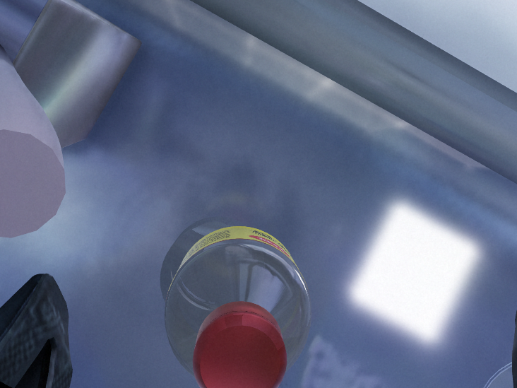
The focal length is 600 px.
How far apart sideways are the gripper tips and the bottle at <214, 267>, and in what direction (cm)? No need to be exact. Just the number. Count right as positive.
-3
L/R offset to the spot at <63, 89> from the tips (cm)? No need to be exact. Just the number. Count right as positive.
-9
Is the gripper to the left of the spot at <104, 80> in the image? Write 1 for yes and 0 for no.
0
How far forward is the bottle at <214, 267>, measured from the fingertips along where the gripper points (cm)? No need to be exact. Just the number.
7
